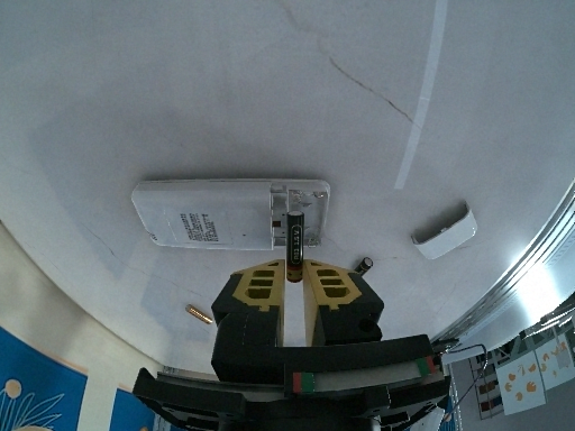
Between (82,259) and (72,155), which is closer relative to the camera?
(72,155)

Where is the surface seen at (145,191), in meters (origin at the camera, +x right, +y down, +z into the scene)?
(-0.090, -0.015, 0.140)

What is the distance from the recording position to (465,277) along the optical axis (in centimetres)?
24.1

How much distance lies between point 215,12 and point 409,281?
27.7cm

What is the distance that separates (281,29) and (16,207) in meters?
0.338

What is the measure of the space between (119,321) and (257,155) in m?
0.457

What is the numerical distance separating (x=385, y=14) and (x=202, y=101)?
102 mm

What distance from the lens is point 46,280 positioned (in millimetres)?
290

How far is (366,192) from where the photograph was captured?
0.520ft

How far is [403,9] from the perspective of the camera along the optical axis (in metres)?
0.080

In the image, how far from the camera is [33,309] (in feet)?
0.805

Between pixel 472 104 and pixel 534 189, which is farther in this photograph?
pixel 534 189

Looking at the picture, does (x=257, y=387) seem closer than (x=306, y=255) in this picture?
Yes

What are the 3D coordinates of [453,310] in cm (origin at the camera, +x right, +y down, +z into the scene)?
(25.7, 14.7, 31.0)

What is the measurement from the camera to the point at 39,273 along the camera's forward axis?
0.904 ft

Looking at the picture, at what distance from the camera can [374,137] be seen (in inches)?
5.14

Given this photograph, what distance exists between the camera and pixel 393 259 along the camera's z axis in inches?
8.29
